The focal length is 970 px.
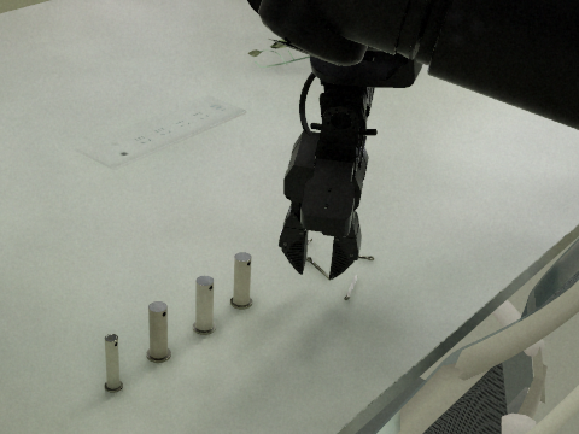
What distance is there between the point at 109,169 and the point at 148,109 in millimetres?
215

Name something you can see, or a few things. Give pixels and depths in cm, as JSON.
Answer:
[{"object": "chair", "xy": [491, 364], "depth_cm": 85.4}]

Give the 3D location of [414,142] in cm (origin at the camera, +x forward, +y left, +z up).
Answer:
(152.2, -19.7, 11.7)

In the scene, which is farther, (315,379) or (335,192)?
(315,379)

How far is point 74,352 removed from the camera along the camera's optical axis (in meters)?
1.036

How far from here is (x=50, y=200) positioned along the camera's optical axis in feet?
4.287

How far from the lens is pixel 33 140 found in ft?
4.778

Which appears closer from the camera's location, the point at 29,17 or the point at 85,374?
the point at 85,374

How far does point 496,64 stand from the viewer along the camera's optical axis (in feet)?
1.789

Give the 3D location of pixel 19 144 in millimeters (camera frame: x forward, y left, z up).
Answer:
(1444, 401, 109)

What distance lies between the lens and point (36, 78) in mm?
1654

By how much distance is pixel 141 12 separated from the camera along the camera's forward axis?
6.469 ft

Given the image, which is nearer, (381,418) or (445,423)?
(445,423)

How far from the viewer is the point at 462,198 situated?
4.513 feet

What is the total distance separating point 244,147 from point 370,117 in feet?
0.801

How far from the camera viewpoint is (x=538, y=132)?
158.4 cm

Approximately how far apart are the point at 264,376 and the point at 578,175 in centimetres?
68.0

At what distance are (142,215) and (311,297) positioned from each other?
0.918 ft
